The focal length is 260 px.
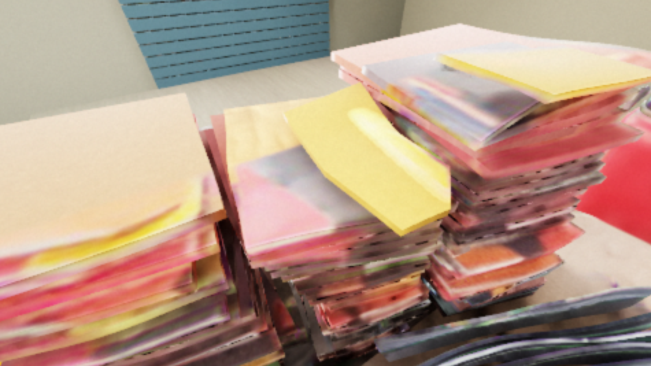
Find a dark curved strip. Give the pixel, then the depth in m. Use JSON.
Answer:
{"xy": [625, 295], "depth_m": 0.140}

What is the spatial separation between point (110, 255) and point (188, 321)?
0.025m

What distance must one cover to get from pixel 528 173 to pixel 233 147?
0.105 metres

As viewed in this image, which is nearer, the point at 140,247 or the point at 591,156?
the point at 140,247

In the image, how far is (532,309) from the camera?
4.96 inches

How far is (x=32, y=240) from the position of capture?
0.205 ft

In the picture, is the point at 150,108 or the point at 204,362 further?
the point at 150,108

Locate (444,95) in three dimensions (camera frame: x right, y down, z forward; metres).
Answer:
(0.033, -0.023, 0.071)

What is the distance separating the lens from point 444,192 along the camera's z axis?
0.208 feet

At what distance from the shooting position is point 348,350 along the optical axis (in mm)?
151

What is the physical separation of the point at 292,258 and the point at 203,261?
25 mm

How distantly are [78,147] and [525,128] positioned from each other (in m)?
0.147

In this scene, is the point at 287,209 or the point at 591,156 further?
the point at 591,156

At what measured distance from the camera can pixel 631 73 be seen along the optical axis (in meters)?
0.068

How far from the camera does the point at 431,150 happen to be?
0.334ft

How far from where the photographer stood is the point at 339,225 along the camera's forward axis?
62mm

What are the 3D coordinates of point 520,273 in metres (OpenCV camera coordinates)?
(0.099, 0.046, 0.124)

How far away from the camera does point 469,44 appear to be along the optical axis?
121 millimetres
